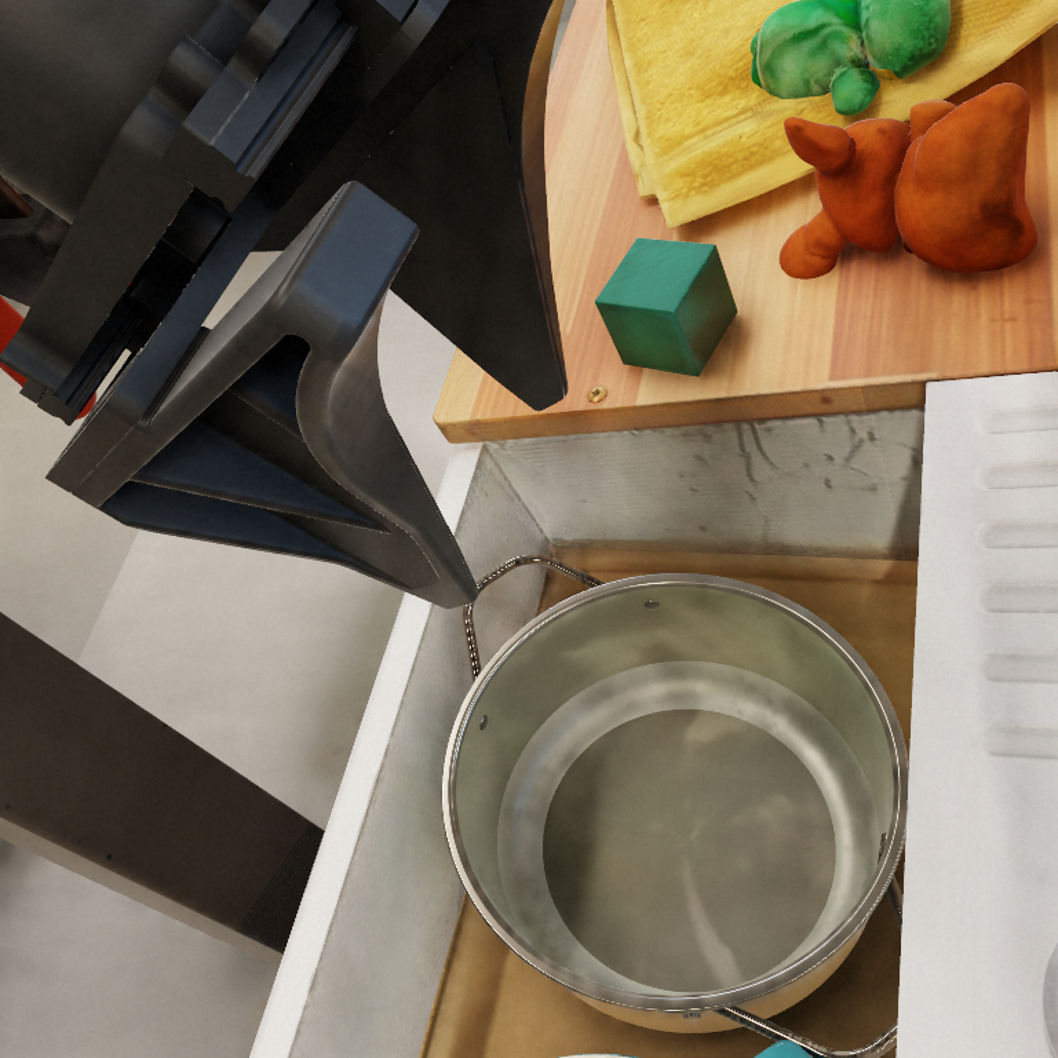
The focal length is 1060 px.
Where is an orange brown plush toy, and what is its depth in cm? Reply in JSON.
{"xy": [951, 159], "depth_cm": 29.6}
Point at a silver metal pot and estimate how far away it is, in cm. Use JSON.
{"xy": [609, 761], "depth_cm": 37.1}
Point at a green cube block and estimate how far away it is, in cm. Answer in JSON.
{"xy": [645, 294], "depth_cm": 32.4}
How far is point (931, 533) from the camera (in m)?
0.273
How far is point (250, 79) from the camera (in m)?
0.127
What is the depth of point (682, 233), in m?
0.381
